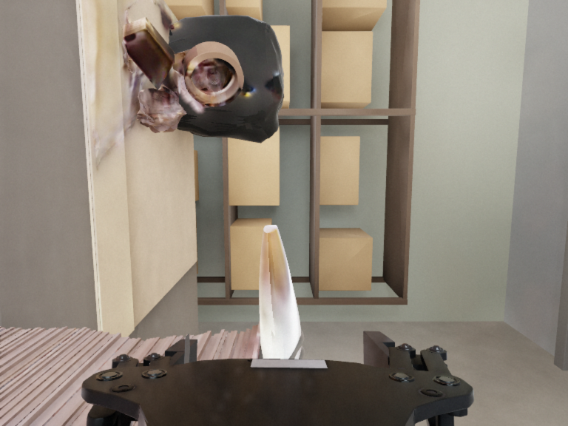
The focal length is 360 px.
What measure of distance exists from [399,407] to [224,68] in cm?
64.8

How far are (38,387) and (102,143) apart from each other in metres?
0.362

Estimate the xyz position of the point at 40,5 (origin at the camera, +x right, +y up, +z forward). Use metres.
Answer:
(-0.261, 0.222, 0.384)

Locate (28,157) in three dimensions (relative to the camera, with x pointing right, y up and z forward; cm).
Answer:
(-26.1, 5.7, 36.6)

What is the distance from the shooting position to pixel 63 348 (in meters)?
0.266

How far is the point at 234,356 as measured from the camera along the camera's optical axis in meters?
0.251

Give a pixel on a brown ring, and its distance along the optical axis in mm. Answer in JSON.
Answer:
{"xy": [216, 72], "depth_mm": 626}

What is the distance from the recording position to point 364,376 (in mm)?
88

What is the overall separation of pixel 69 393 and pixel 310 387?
0.675 ft

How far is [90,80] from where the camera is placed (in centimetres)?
47.1

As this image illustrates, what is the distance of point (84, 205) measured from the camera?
1.540 ft

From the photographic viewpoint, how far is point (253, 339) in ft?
0.866

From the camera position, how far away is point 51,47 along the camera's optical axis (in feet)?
1.319

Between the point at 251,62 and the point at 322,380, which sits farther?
the point at 251,62

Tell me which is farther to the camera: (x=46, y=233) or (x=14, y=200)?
(x=46, y=233)

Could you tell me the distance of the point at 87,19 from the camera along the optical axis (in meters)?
0.464

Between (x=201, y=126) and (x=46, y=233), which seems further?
(x=201, y=126)

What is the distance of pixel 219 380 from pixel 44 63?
442 mm
